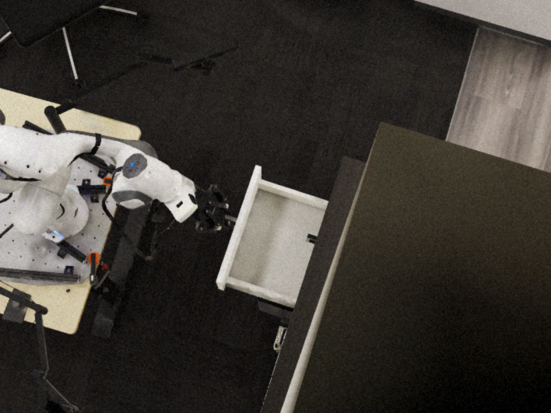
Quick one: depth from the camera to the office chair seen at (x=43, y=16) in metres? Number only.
3.62
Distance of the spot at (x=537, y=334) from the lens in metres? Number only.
1.09
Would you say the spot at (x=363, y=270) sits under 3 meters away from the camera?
yes
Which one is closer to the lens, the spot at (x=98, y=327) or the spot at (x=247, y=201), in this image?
spot at (x=247, y=201)
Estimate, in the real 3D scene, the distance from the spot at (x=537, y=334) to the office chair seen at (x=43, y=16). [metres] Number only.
2.92
